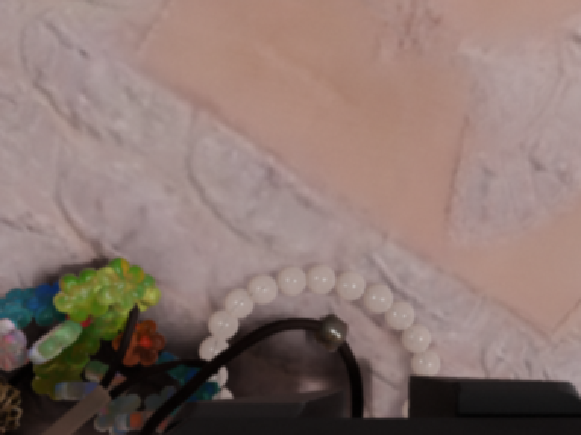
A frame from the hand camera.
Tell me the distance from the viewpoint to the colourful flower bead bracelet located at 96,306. 6.8 inches
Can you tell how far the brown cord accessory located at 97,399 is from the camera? 6.8 inches
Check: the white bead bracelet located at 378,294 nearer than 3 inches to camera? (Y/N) N
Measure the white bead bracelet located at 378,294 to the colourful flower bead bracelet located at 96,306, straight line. 2.8 inches
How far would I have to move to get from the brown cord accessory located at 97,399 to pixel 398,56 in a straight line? 4.4 inches
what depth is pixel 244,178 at 7.1 inches
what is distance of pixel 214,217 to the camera 7.3 inches
